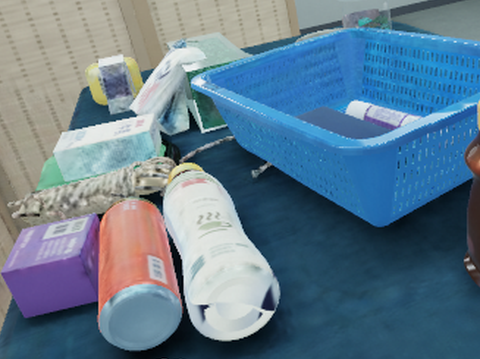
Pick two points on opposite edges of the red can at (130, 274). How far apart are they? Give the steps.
Real size ~ 5.6 cm
Edge pixels: (98, 274), (176, 274)
Size in pixels = 176 - 98 = 78 px
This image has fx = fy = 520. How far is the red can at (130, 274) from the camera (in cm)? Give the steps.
Distance from the camera = focal length * real size / size in pixels = 520 * 5.6 / 78 = 37.3 cm
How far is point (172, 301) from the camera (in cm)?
35.7
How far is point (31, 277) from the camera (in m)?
0.41
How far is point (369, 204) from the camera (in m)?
0.43
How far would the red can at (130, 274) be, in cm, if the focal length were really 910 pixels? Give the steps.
Distance from the camera = focal length * real size / size in pixels = 910 * 5.6 / 78 = 65.3 cm
